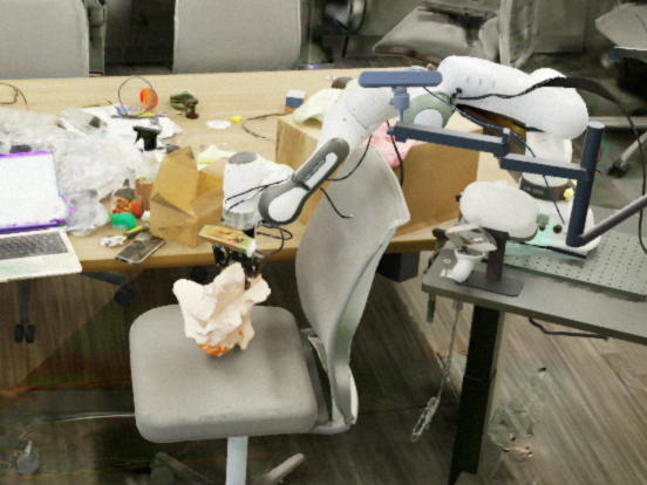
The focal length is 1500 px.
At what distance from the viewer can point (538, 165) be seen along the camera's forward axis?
3.071 meters

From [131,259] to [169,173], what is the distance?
28.8 cm

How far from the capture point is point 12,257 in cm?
378.1

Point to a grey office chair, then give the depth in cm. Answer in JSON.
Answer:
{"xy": [188, 396], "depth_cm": 356.6}

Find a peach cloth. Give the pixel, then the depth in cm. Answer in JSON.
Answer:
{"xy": [210, 306], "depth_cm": 357.5}

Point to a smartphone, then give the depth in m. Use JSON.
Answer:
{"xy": [136, 258], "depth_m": 3.827}

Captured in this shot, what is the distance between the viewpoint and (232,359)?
371.9 centimetres

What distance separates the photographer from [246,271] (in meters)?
3.661

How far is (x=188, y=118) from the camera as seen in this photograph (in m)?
4.638

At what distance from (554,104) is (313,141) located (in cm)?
75.0

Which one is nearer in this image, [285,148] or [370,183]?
[370,183]

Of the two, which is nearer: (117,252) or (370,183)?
(370,183)

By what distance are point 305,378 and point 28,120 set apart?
49.34 inches

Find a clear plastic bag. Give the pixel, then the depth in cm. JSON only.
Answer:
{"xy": [79, 165], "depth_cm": 407.9}

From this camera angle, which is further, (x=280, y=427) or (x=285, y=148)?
(x=285, y=148)

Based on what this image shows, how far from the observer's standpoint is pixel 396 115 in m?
3.501

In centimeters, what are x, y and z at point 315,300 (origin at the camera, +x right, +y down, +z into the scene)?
(-1.9, 14.3, 371.0)

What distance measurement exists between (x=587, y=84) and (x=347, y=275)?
27.85 inches

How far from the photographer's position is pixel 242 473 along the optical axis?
3.874 m

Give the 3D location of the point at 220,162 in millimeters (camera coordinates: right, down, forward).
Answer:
(-277, -217, 4064)

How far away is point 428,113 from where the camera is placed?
340.8 cm
